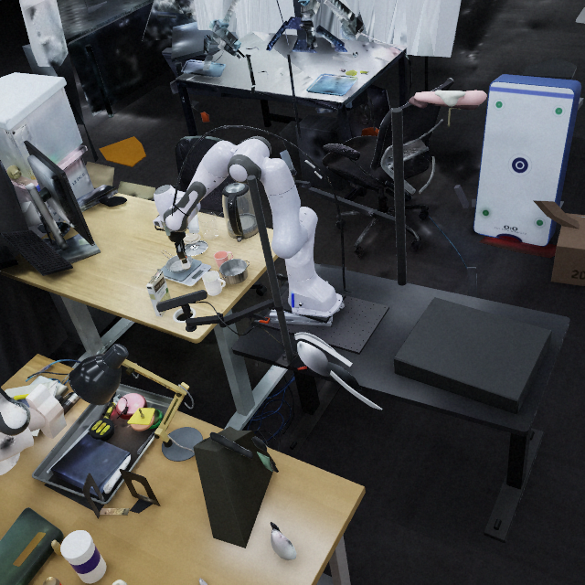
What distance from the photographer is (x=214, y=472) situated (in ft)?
6.520

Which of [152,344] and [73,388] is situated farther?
[152,344]

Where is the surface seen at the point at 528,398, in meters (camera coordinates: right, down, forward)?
(0.794, 0.358, 2.217)

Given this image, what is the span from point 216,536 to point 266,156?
1.278 meters

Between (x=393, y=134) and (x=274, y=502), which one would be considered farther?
(x=393, y=134)

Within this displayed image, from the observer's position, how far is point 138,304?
2.804m

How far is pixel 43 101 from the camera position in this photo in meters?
3.272

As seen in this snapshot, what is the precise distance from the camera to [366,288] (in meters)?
2.786

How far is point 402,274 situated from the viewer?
272.5 centimetres

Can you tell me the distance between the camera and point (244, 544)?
6.467 feet

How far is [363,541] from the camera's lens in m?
2.649

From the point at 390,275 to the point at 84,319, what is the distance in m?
1.754

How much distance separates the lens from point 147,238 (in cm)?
319.3

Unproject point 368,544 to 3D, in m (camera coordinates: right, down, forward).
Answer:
(0.305, 1.007, 2.637)

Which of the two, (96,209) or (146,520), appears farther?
(96,209)

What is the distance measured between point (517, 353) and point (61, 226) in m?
2.216

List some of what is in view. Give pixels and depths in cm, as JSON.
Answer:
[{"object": "dark tapered container", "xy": [239, 485], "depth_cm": 200.6}, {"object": "metal tray", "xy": [88, 417], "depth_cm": 245.6}, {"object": "navy rectangular block", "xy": [73, 463], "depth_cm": 224.8}, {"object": "black monitor", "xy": [51, 185], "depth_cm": 289.9}, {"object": "flat dark box", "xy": [481, 353], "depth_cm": 230.8}, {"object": "bookend", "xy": [89, 484], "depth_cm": 206.2}]

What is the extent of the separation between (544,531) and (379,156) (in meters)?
2.054
